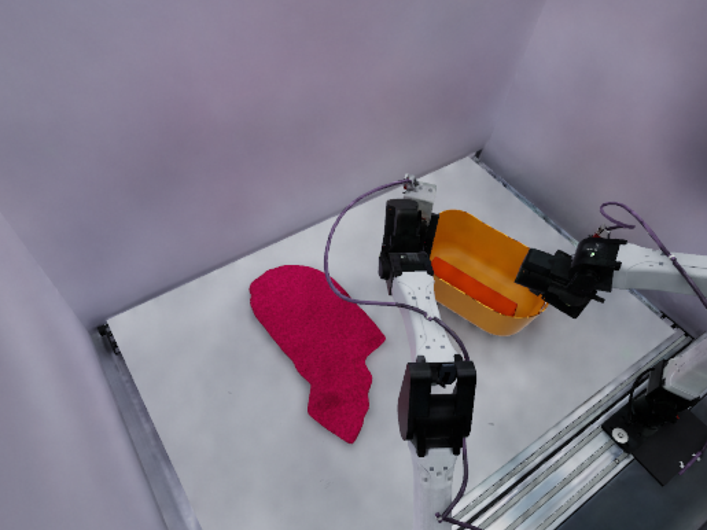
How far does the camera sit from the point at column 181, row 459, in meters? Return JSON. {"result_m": 0.887}
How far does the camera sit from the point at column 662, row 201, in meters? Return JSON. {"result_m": 1.161}
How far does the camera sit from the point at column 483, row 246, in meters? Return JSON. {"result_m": 1.208}
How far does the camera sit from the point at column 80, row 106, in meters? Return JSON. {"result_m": 0.688}
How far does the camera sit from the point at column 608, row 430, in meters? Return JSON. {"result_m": 1.003}
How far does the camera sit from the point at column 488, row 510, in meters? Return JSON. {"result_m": 0.897}
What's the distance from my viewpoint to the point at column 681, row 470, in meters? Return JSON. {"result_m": 0.973}
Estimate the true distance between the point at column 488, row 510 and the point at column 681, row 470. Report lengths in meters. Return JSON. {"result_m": 0.399}
